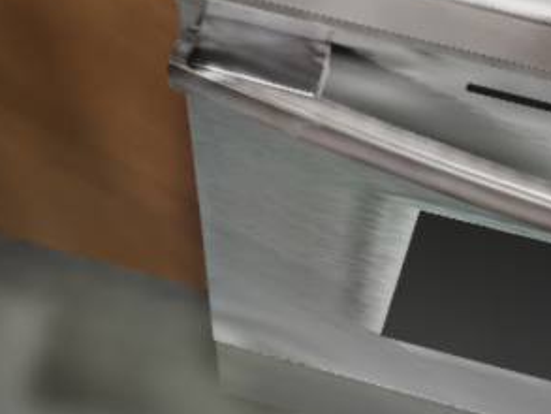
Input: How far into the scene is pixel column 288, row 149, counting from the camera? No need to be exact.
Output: Close to 68 cm.
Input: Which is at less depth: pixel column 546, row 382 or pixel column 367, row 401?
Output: Should be pixel column 546, row 382.
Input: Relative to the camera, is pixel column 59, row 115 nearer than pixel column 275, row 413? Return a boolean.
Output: true
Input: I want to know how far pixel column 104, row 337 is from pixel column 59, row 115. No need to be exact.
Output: Around 44 cm, point to point.
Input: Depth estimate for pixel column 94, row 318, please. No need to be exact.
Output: Pixel column 94, row 318 sits about 134 cm away.
